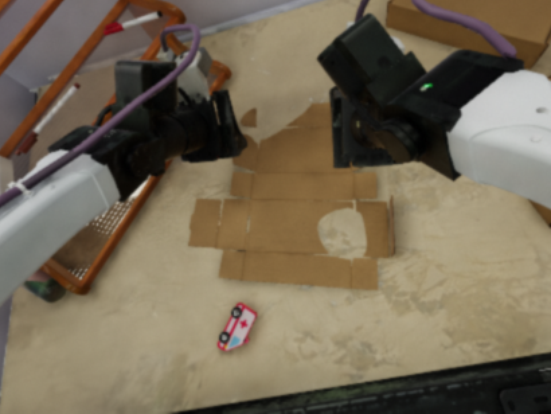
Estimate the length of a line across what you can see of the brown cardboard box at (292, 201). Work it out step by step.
Actual size ≈ 30.0 cm
Edges: (286, 283), (299, 116)
Size in the image = √((299 − 286)² + (283 − 116)²) = 168 px
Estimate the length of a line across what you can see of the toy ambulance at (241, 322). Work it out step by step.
Actual size ≈ 6.9 cm
Edges: (228, 350), (249, 307)
Size in the image = √((249 − 228)² + (350 − 307)²) = 48 px
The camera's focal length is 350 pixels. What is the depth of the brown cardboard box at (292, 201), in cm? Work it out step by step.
Distance = focal length × actual size ÷ size in the image = 350 × 30.0 ÷ 168 = 62.5 cm
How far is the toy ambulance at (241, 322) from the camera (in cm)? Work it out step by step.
Distance = focal length × actual size ÷ size in the image = 350 × 6.9 ÷ 48 = 50.3 cm
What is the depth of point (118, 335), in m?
0.58
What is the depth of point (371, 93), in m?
0.29
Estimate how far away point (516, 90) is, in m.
0.20
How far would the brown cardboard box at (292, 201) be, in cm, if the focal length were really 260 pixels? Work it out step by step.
Distance = focal length × actual size ÷ size in the image = 260 × 30.0 ÷ 168 = 46.4 cm
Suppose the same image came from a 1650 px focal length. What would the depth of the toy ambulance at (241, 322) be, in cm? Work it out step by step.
Distance = focal length × actual size ÷ size in the image = 1650 × 6.9 ÷ 48 = 237.2 cm
